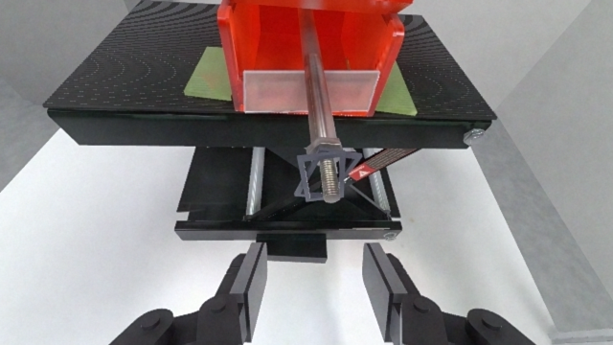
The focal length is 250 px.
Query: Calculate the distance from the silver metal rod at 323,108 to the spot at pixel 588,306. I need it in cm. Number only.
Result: 177
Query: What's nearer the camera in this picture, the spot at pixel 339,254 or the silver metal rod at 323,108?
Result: silver metal rod at 323,108
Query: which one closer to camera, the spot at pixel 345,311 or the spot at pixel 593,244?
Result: spot at pixel 345,311
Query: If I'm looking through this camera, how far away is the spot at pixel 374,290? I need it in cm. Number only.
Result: 11
